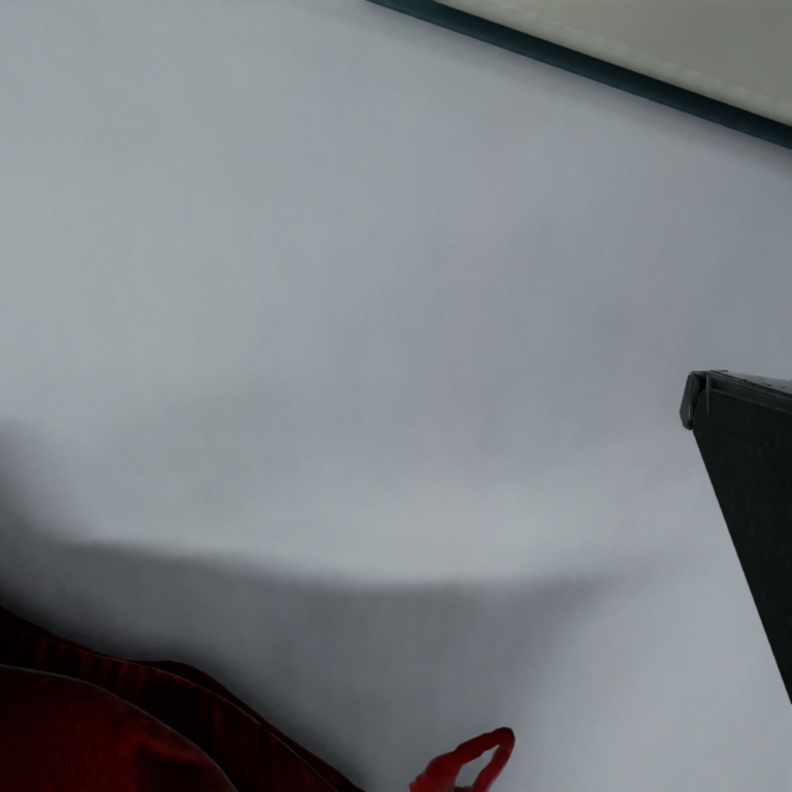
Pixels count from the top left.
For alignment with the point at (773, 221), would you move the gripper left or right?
Right, as far as I can tell.
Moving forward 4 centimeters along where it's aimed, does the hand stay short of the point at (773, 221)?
Yes
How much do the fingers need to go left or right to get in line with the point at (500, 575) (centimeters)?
It comes to 4.5 centimeters to the right.
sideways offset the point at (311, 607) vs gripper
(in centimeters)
Looks like 1.1 centimeters to the right.
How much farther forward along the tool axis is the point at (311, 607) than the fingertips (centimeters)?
5.9 centimeters along the approach axis.
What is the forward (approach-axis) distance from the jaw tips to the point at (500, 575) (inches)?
2.3 inches.
